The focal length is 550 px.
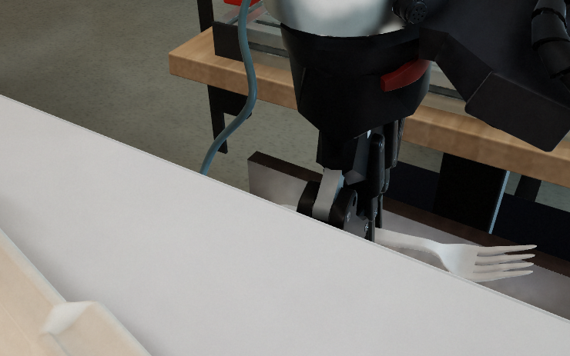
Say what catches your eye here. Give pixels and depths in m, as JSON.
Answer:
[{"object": "white utensil", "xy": [457, 260], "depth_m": 0.361}]

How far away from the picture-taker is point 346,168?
0.924 feet

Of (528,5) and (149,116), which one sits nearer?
(528,5)

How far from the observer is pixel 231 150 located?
5.628ft

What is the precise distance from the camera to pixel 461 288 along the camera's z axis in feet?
0.559

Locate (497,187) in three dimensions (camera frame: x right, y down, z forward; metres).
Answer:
(0.268, 0.013, 0.696)

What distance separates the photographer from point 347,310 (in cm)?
16.5

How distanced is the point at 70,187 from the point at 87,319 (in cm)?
9.7

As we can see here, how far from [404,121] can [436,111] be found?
0.126 m

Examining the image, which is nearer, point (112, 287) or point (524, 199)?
point (112, 287)

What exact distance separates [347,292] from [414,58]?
124 mm

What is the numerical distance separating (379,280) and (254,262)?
0.041 m

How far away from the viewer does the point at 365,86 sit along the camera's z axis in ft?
0.818

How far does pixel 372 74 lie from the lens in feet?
0.804

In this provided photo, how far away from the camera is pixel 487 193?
708 millimetres

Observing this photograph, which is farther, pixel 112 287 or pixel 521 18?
pixel 521 18

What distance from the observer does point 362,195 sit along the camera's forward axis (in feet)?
1.069

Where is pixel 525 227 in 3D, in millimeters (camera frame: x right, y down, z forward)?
(457, 95, 1046)
